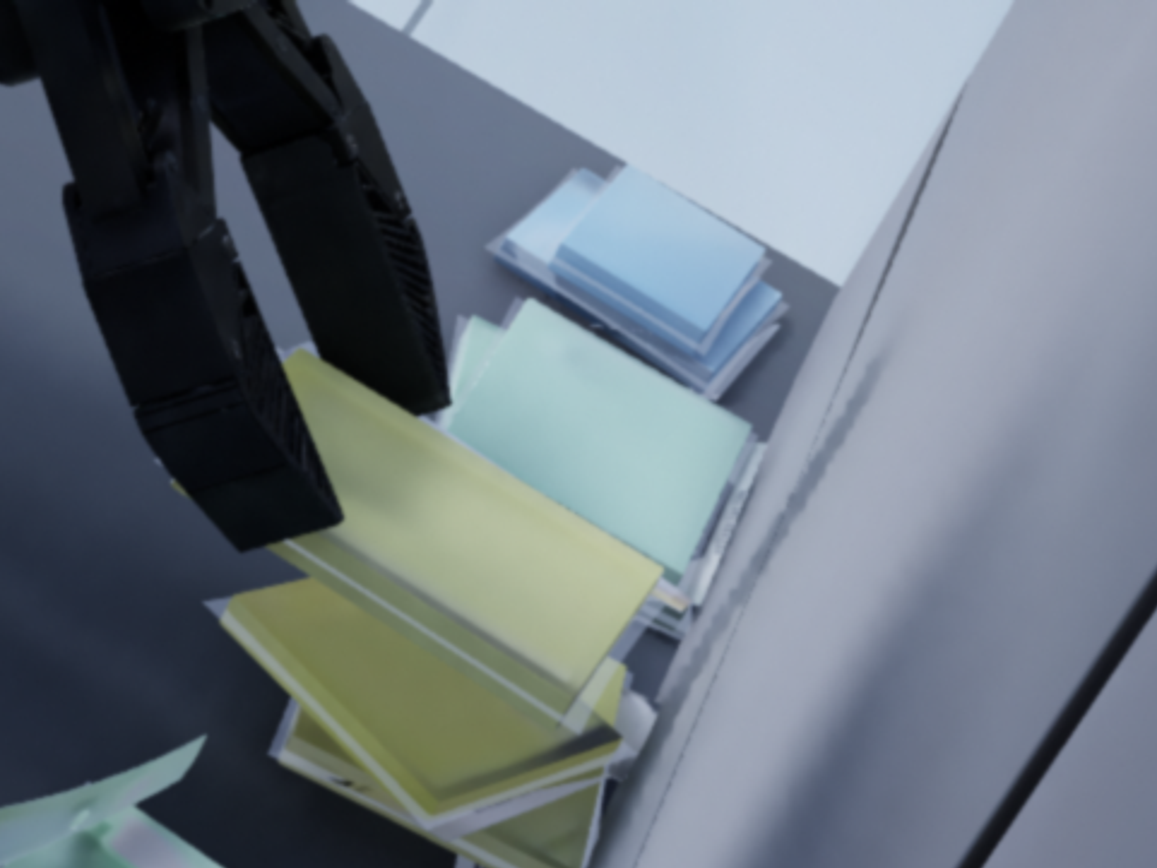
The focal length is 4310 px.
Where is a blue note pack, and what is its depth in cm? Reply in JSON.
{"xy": [691, 251], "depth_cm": 131.6}
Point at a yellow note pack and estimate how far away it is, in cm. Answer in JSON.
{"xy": [503, 563], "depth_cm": 99.1}
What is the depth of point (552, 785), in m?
1.038
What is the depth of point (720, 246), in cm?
132.8
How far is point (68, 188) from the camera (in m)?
0.932
